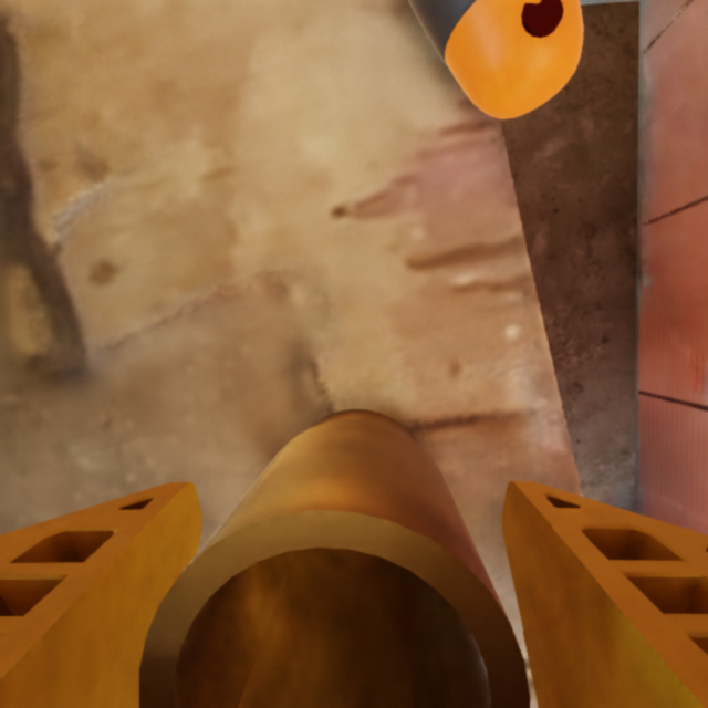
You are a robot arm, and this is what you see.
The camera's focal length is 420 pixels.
> How far to the side of the end effector does the spot at pixel (1,124) lie?
left: 9.4 centimeters
> wrist cam: the spot at pixel (1,124) above or below the jaws' center line, how far
up: 7.4 centimeters
> Depth estimate for the spot at pixel (111,351), please.
11.4 centimeters
> Fingertips: closer than 2 centimeters to the spot at pixel (465,403)?
no
> Please tell me if, in the camera image, the end effector must shift up or down to be aimed at the spot at pixel (111,351).
up
